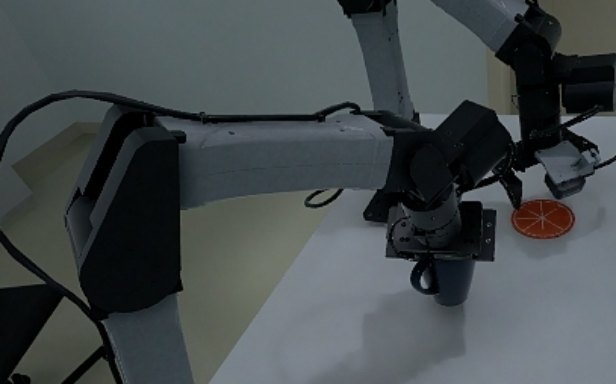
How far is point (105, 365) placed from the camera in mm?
1837

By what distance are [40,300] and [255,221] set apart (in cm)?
102.7

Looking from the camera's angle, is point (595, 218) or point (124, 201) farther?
point (595, 218)

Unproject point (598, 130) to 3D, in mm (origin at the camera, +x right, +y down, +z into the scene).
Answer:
(572, -120, 923)

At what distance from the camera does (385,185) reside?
1.380 ft

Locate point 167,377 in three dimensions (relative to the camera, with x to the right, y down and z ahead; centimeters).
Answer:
(-11.8, 15.7, 40.6)

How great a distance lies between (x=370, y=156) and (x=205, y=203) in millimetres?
139

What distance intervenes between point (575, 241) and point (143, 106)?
2.155 feet

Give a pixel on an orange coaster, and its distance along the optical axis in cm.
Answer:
(547, 215), 77.4 cm

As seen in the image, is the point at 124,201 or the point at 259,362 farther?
the point at 259,362

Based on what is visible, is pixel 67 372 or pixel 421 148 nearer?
pixel 421 148

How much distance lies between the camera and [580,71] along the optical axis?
2.030 ft

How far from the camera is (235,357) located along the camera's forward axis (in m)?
0.726

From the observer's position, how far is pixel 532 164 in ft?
2.290

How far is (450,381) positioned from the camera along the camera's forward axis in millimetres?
589

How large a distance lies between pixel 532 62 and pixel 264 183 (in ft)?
1.442

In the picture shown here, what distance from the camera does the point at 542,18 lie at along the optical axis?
0.635 m

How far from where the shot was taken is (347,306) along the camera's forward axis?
744mm
